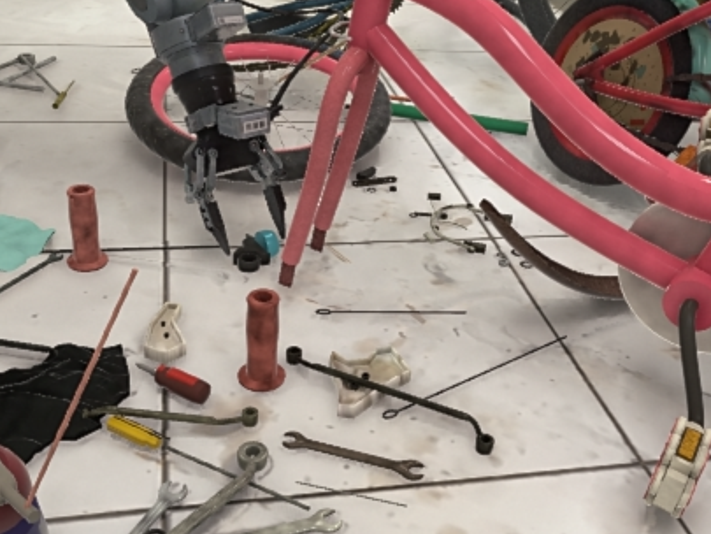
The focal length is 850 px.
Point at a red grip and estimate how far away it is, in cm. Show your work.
Pixel: (265, 336)
Opposite edges: (261, 288), (261, 391)
Apparent span = 391 - 288 = 103 px
Physical span: about 9.3 cm
Depth = focal length * physical span / apparent span = 850 * 9.3 / 103 = 76.7 cm
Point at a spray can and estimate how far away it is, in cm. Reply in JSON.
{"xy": [6, 492], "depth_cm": 44.5}
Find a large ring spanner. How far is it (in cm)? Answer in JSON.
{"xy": [253, 457], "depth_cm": 65.9}
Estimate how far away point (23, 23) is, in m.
1.666
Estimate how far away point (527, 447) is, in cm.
71.0
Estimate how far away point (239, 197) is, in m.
1.074
